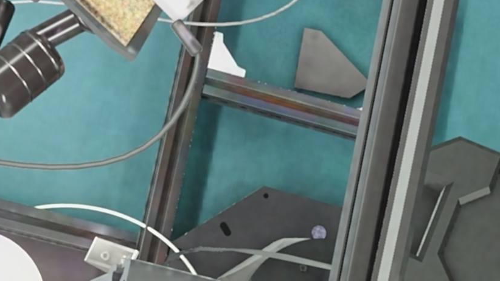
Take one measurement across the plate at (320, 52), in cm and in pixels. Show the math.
Real size ≈ 4.6 cm
Edges: (298, 57), (356, 69)
Apparent size = √((356 − 298)² + (69 − 57)²) = 59 px
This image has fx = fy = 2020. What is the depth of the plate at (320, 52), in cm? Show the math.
Depth = focal length × real size / apparent size = 2020 × 4.6 / 59 = 157.5 cm
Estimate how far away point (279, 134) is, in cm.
152.8
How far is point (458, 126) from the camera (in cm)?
156.7
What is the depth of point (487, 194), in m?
1.049
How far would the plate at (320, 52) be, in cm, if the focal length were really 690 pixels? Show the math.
Depth = focal length × real size / apparent size = 690 × 4.6 / 59 = 53.8 cm
